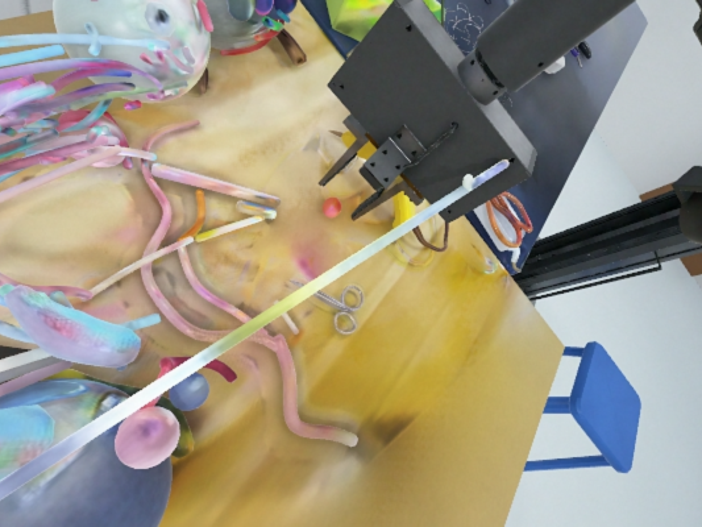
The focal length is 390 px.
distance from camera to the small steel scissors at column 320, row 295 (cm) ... 40.6
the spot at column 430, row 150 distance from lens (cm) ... 30.1
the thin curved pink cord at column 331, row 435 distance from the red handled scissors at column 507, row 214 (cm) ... 40.1
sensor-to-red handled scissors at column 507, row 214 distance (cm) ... 57.1
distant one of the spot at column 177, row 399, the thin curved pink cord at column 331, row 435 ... thin curved pink cord at column 331, row 435
